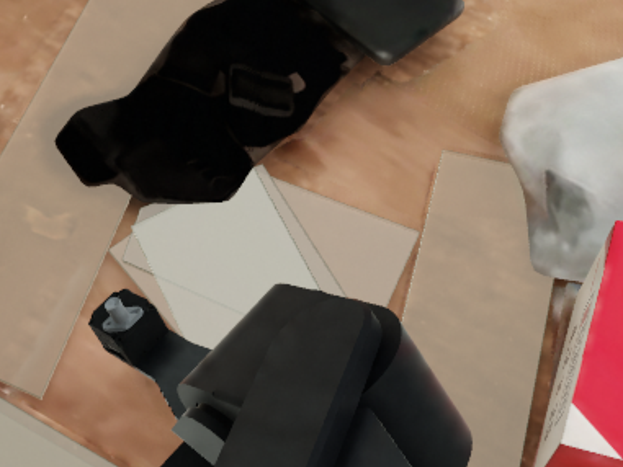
the surface at (x=66, y=144) z-depth (metres): 0.741
the surface at (x=164, y=342) distance from lens (metres): 0.579
the surface at (x=358, y=105) depth value (metres): 0.774
the surface at (x=573, y=40) camera distance (metres): 0.802
the surface at (x=267, y=62) distance from viewpoint (metres): 0.747
